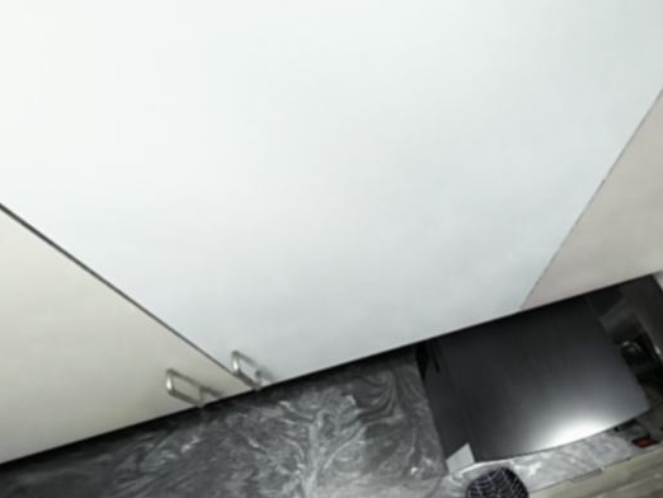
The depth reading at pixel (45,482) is 43.6in.
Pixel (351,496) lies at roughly 37.2in from the camera.
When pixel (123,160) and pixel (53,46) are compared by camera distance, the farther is pixel (123,160).
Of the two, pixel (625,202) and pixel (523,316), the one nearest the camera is pixel (625,202).
